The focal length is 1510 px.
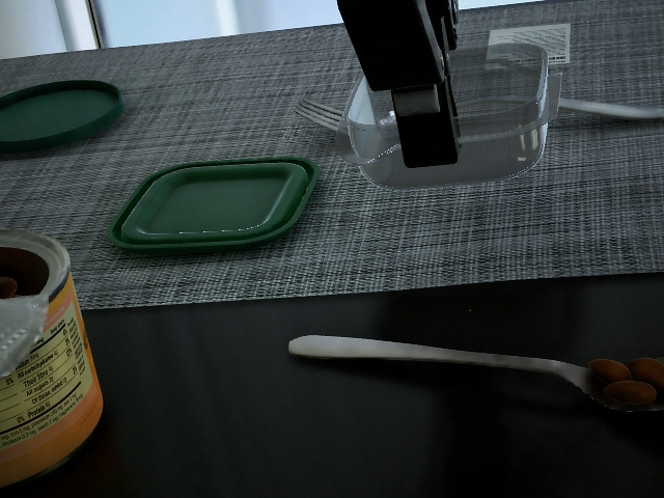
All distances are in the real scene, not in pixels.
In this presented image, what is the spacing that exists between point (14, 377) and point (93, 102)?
0.36 metres

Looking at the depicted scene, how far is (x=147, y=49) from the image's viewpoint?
92.3 centimetres

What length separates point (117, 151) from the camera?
0.78 metres

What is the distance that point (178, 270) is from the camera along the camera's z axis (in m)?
0.65

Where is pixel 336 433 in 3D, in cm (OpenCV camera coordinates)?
(0.2, 6.4, 52.2)

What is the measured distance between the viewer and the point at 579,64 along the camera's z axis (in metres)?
0.79

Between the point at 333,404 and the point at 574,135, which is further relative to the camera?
the point at 574,135

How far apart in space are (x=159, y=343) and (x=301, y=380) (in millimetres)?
71

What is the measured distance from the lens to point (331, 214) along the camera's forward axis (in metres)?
0.68

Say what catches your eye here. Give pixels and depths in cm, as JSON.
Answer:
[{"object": "green round dish", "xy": [48, 125], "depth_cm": 82.6}, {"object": "fork", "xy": [595, 110], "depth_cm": 71.4}, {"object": "green square lid", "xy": [189, 218], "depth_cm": 68.7}, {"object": "silver spoon", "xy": [319, 343], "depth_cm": 57.1}, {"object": "almond", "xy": [610, 372], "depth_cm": 51.1}]

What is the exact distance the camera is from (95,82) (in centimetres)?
86.4

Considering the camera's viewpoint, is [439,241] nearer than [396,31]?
No

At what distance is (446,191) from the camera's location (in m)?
0.68

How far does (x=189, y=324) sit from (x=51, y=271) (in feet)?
0.29

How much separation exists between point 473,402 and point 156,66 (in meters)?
0.43

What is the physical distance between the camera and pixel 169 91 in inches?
33.53

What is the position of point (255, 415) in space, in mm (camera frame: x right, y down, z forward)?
(-27, 60, 540)

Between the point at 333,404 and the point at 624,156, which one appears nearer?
the point at 333,404
